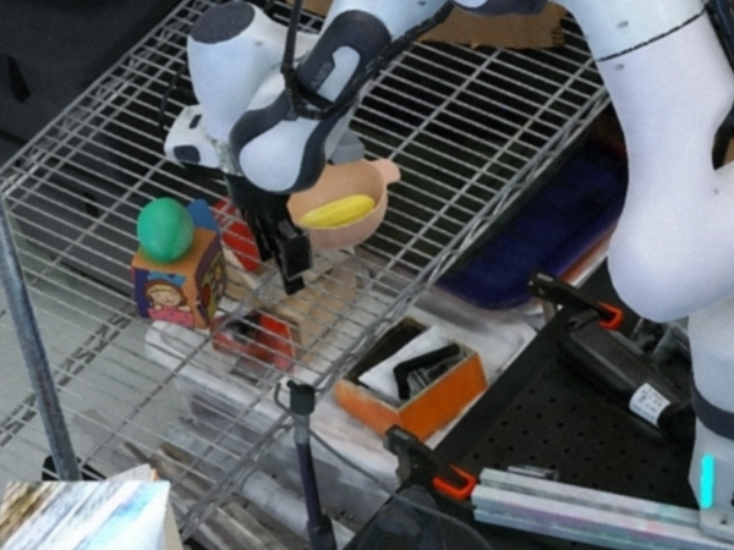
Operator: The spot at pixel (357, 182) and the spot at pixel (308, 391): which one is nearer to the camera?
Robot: the spot at pixel (308, 391)
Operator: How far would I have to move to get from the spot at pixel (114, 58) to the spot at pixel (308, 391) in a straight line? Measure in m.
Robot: 1.21 m
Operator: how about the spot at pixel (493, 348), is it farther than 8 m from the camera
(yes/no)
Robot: no
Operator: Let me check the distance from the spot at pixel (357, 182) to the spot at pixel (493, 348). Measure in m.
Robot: 0.49 m
